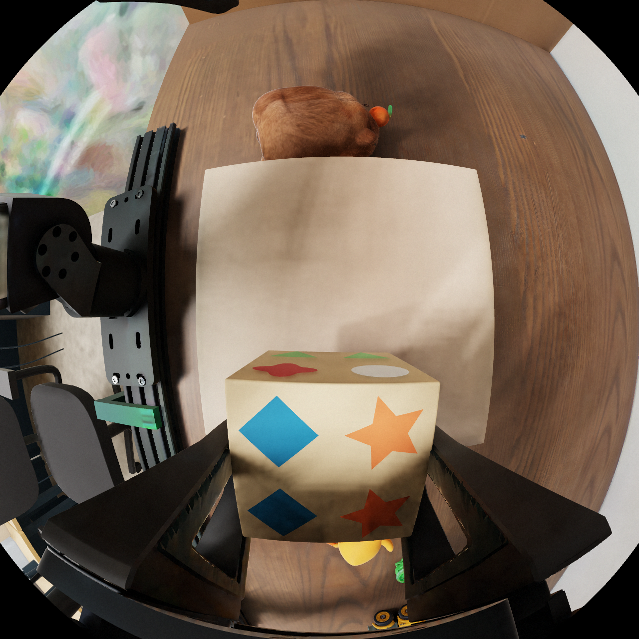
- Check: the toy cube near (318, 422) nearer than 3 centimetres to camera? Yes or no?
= no
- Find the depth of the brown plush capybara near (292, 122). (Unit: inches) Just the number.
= 6.6
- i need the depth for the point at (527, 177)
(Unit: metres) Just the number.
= 0.234
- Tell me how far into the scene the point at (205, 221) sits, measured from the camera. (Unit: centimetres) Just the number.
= 14.5
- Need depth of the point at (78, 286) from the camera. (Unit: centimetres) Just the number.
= 12.5
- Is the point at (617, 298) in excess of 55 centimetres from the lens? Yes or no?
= no
